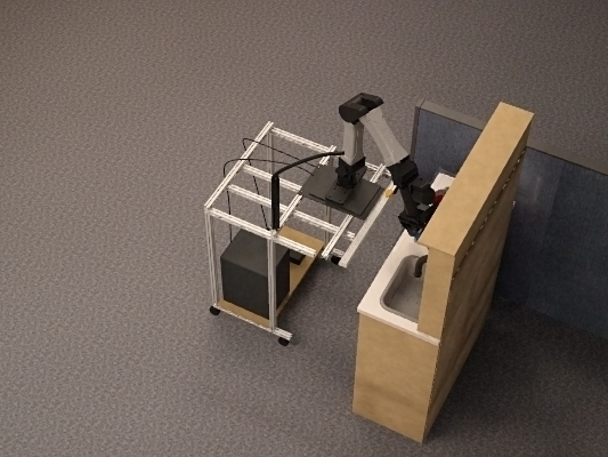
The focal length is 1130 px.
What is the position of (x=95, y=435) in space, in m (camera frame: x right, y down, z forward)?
(-0.741, 0.735, 4.015)

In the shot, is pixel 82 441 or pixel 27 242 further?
pixel 27 242

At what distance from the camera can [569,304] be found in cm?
425.8

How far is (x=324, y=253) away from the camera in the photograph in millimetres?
3734

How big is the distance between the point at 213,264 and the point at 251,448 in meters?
0.67

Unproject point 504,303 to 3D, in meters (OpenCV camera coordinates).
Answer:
(0.776, 0.289, 4.406)

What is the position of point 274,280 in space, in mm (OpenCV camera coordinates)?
(-105, 183, 4007)

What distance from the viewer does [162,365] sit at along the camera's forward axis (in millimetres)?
4209

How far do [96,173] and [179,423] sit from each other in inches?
50.76

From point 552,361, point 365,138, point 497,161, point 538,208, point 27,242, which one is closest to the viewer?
point 497,161

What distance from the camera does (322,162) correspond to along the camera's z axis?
157.57 inches

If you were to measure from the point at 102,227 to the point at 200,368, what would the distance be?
0.81 m

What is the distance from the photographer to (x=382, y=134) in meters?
3.54

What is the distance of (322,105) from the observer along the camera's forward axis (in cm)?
510.0

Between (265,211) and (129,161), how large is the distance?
0.65 m

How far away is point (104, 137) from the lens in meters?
4.96

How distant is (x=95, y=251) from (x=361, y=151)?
53.14 inches

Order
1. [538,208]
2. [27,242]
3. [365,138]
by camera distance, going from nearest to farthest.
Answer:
[538,208] < [27,242] < [365,138]

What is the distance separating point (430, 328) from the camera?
350.0 cm

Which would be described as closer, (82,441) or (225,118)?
(82,441)

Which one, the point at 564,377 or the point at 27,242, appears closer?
the point at 564,377

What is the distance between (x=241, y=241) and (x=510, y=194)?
1012mm

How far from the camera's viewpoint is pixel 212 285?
13.791 ft
